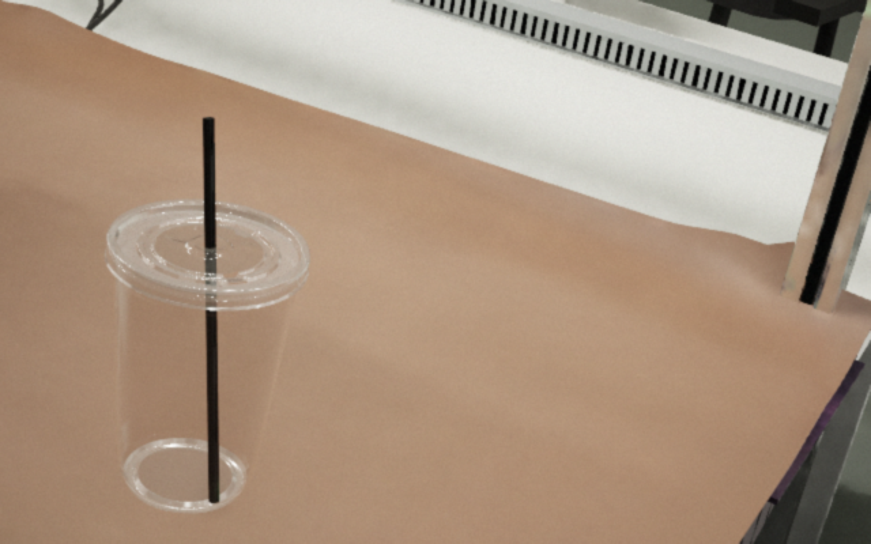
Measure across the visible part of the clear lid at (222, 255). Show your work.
Actual size ≈ 9.8 cm
Edges: (106, 244), (308, 264)
Apparent size = √((308 - 106)² + (264 - 244)²) = 203 px
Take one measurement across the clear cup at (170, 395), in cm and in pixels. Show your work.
Actual size ≈ 7.8 cm
Edges: (115, 390), (269, 406)
Apparent size = √((269 - 115)² + (406 - 390)²) = 155 px
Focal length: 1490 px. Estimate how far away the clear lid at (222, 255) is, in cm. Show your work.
Distance from the camera = focal length · actual size / apparent size = 1490 · 9.8 / 203 = 71.9 cm
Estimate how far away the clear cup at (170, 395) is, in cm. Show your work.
Distance from the camera = focal length · actual size / apparent size = 1490 · 7.8 / 155 = 75.0 cm
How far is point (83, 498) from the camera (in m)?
0.78
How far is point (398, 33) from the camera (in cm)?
159.5
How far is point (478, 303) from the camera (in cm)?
104.2
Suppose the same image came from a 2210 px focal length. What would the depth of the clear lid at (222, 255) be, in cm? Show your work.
Distance from the camera = focal length · actual size / apparent size = 2210 · 9.8 / 203 = 106.7 cm
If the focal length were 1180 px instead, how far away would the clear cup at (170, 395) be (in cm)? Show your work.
Distance from the camera = focal length · actual size / apparent size = 1180 · 7.8 / 155 = 59.4 cm
